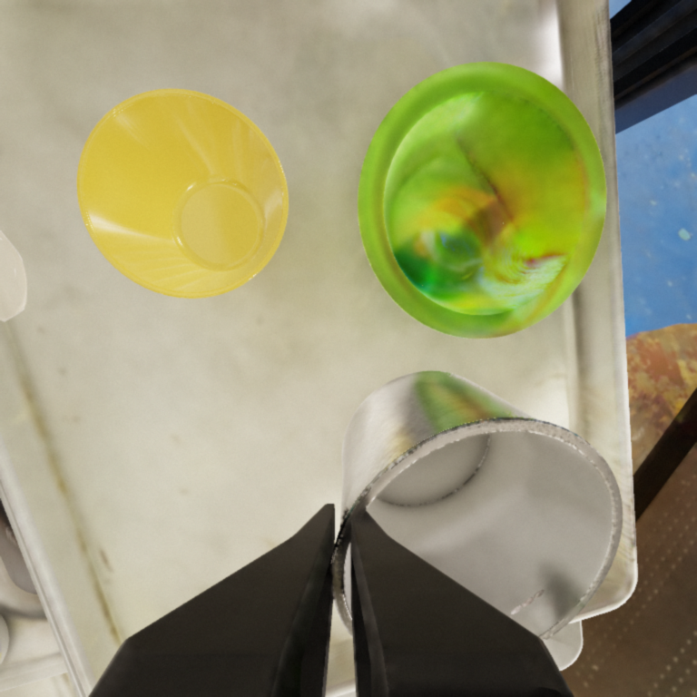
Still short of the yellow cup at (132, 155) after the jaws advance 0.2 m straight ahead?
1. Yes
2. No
2. No
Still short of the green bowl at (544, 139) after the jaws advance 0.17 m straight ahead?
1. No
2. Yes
1. No
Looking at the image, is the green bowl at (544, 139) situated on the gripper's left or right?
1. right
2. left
1. right
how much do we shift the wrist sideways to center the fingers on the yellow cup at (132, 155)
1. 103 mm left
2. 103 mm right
1. 103 mm left
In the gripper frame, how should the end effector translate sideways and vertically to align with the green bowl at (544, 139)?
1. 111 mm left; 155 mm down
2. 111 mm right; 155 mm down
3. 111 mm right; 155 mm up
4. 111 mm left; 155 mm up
3. 111 mm right; 155 mm up
